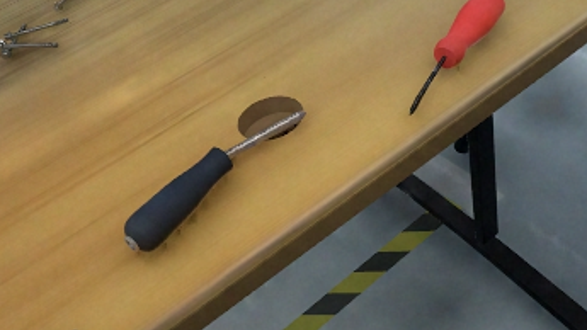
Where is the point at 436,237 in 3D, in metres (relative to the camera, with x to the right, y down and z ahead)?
(0.285, 0.143, 1.276)

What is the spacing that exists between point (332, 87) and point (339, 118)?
3.8 centimetres

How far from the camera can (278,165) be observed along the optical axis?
1.400ft

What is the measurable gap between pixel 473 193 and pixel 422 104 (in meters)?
0.69

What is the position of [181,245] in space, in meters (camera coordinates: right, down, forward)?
(-0.072, 0.051, 0.394)

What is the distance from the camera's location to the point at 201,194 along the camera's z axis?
402 mm

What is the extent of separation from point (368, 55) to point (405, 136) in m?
0.10

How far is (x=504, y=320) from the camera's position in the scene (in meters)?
1.12

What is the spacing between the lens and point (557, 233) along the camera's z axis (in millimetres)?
1221

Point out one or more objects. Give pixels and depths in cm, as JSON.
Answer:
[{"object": "dark handled screwdriver", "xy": [170, 206], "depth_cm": 38.6}]

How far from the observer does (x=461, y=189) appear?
4.426 feet

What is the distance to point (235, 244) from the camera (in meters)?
0.39

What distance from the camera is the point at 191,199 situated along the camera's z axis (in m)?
0.40

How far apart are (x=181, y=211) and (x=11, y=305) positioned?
0.12 metres

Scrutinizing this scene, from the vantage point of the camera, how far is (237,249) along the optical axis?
38.1 centimetres
